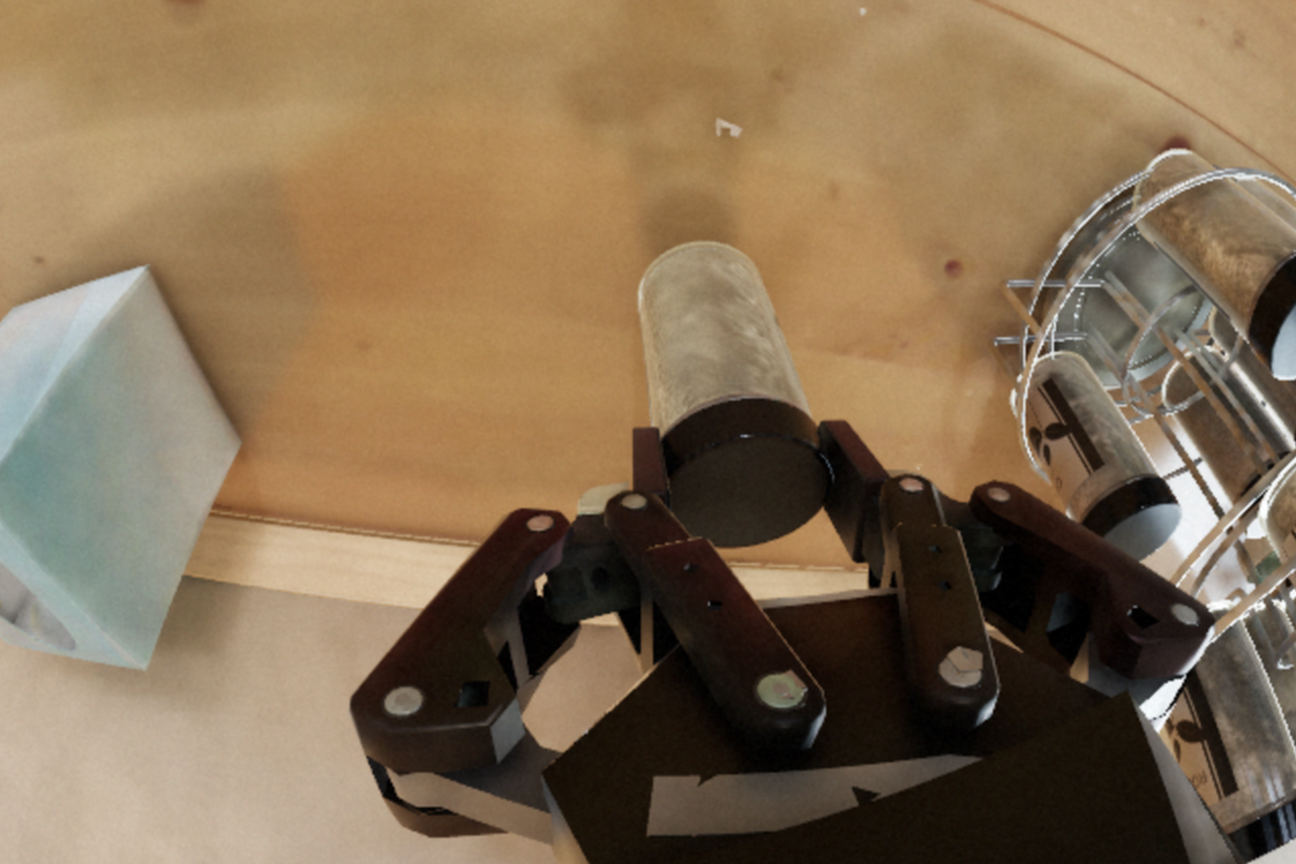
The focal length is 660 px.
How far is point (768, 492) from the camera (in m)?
0.160
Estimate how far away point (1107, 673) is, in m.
0.084
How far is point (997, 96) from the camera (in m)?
0.188
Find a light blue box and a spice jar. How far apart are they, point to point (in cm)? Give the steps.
Light blue box: at (119, 429), depth ≈ 21.0 cm
Spice jar: at (727, 340), depth ≈ 16.9 cm
Offset in the image plane ≈ 23.2 cm
Depth offset = 21.0 − 16.9 = 4.1 cm
Straight-line distance = √(offset in the image plane² + depth offset²) = √(23.2² + 4.1²) = 23.6 cm
